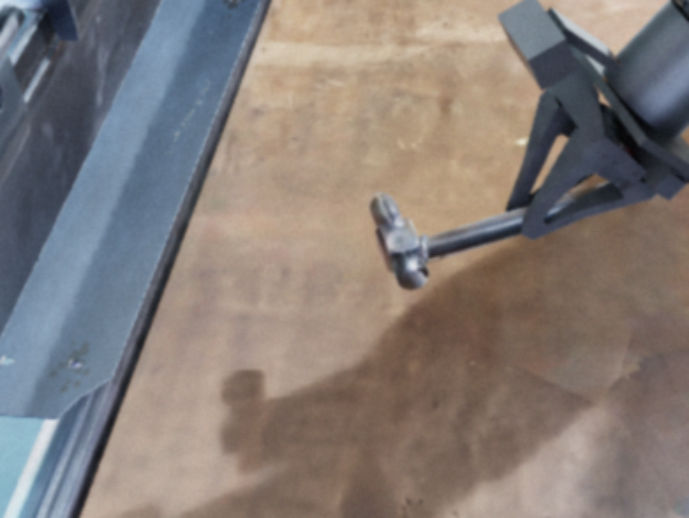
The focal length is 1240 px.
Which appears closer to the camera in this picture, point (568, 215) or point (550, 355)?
point (568, 215)

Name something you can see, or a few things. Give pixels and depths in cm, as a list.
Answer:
- grey hammer (393, 240): 71.8 cm

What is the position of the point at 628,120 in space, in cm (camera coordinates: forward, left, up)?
(65.4, -15.1, 7.3)

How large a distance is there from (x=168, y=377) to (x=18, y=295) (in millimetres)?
133

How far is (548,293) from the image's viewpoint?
0.805 meters

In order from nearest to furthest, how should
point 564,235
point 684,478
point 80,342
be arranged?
point 684,478 → point 80,342 → point 564,235

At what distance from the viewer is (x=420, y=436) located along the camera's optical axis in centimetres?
73.8

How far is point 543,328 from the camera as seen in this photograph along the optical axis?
786 millimetres

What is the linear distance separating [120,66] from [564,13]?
393mm

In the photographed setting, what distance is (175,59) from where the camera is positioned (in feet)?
3.089

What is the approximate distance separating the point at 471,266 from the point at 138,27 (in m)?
0.278

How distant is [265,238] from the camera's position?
2.844 ft

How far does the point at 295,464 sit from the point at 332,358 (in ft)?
0.265

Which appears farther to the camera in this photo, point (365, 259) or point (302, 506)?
point (365, 259)

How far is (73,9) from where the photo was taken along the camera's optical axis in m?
0.685

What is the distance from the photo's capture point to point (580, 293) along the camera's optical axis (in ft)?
2.634

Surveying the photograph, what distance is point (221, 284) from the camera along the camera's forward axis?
0.840 metres

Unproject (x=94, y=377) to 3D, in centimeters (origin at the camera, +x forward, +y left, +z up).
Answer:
(73.0, 14.6, -6.9)
